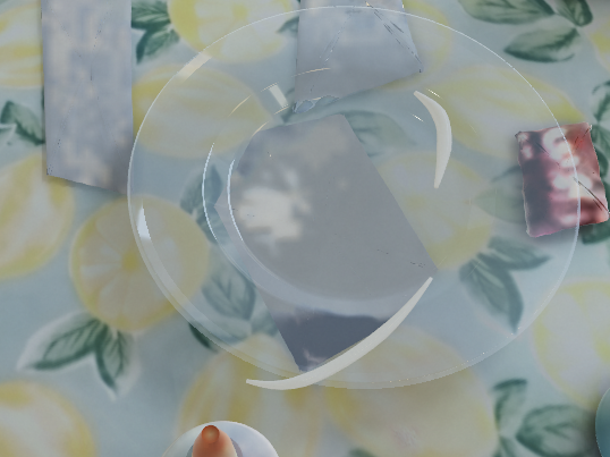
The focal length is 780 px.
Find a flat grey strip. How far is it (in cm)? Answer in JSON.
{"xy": [87, 52], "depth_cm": 47.3}
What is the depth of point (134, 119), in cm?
45.4
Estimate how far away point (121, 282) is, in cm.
40.8
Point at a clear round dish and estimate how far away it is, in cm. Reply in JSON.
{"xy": [248, 203], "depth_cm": 42.6}
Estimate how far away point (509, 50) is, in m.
0.472
